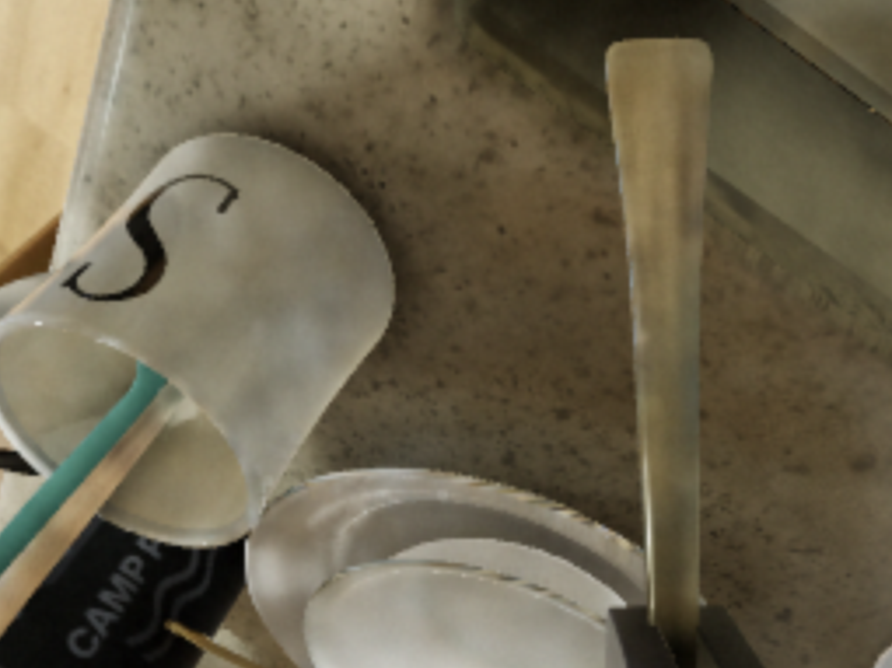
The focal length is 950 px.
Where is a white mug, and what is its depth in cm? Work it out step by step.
Location: (257, 313)
Edges: (96, 234), (303, 442)
Size in pixels = √((303 − 96)² + (442 − 234)²) = 293 px
Actual size ≈ 8.7 cm
Depth = focal length × actual size ÷ size in pixels = 950 × 8.7 ÷ 293 = 28.2 cm
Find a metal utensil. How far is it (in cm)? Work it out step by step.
Location: (666, 239)
Edges: (659, 38), (659, 629)
Size in pixels = 629 − 38 = 591 px
Actual size ≈ 9.7 cm
Depth = focal length × actual size ÷ size in pixels = 950 × 9.7 ÷ 591 = 15.6 cm
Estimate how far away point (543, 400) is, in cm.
35.3
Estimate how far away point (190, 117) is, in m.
0.320
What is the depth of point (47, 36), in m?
1.385
